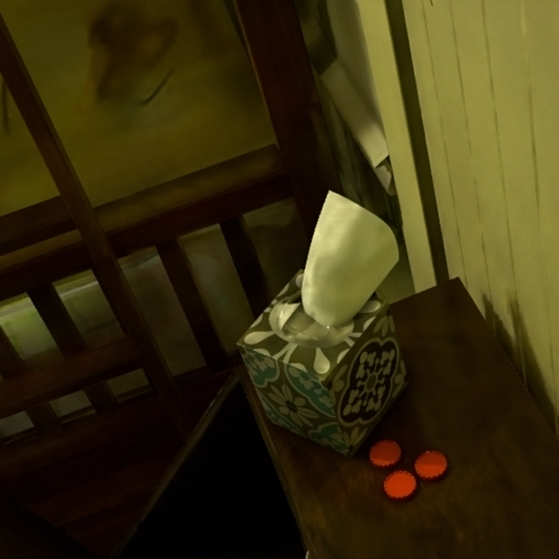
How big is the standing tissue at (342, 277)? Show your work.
True span ≈ 11.9 cm
Edges: (325, 326), (368, 211)
Span in the image = √((368 - 325)² + (326 - 211)²) = 123 px
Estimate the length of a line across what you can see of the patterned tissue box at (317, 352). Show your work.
True span ≈ 16.8 cm
Edges: (263, 311), (389, 407)
Span in the image = √((389 - 263)² + (407 - 311)²) = 158 px
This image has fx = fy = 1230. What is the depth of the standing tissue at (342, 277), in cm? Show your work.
Depth = focal length · true span / span in the image = 1230 · 11.9 / 123 = 119.0 cm
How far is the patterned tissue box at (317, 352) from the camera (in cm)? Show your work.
Depth = focal length · true span / span in the image = 1230 · 16.8 / 158 = 130.8 cm
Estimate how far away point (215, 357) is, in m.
2.045
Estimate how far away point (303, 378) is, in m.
1.188
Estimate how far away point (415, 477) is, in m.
1.242
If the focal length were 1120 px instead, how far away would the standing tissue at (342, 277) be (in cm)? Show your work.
Depth = focal length · true span / span in the image = 1120 · 11.9 / 123 = 108.4 cm
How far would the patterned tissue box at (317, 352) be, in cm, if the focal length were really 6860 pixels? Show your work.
Depth = focal length · true span / span in the image = 6860 · 16.8 / 158 = 729.4 cm
